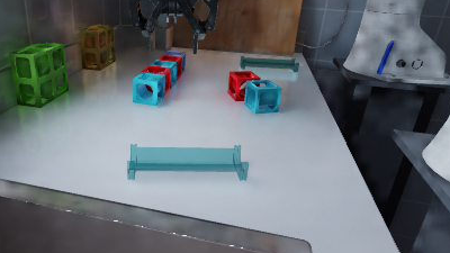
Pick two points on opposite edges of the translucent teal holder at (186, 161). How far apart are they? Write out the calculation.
Actual size ≈ 13.6 cm
Opposite edges: (127, 161), (248, 163)
Size in the image = √((248 - 127)² + (163 - 161)²) = 121 px
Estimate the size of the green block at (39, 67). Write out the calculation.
Actual size ≈ 11.0 cm
Opposite edges: (35, 43), (45, 104)
Size in the image = √((45 - 35)² + (104 - 43)²) = 62 px
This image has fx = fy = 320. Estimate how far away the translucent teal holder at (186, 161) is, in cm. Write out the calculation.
Depth = focal length · actual size / size in the image = 320 · 13.6 / 121 = 36.0 cm
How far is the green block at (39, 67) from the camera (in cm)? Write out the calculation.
Depth = focal length · actual size / size in the image = 320 · 11.0 / 62 = 56.8 cm
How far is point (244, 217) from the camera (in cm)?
31.8
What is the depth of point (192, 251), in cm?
29.5
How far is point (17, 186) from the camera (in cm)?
34.7
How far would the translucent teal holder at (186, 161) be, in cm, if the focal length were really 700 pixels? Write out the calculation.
Depth = focal length · actual size / size in the image = 700 · 13.6 / 121 = 78.7 cm
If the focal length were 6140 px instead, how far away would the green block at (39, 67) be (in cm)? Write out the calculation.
Depth = focal length · actual size / size in the image = 6140 · 11.0 / 62 = 1089.4 cm
